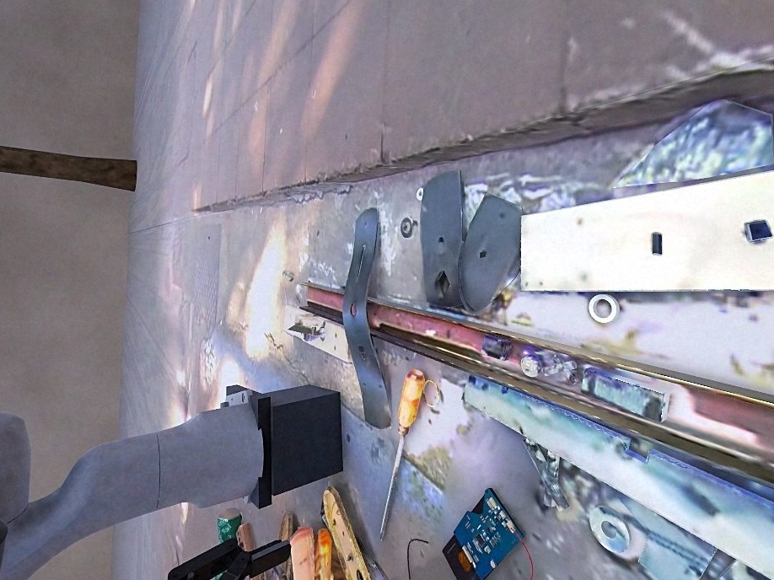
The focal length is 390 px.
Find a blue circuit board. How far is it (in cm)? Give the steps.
Location: (491, 524)
Edges: (458, 524), (500, 562)
Span in pixels = √((500 - 458)² + (562 - 524)²) = 57 px
Actual span ≈ 6.5 cm
Distance from the camera = focal length · actual span / span in pixels = 390 · 6.5 / 57 = 44.5 cm
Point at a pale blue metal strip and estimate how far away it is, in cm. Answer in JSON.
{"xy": [716, 523], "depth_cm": 28.8}
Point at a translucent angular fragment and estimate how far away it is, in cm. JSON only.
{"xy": [717, 138], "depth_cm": 29.8}
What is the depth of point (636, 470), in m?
0.332
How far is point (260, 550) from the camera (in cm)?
39.2
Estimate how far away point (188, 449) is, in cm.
59.9
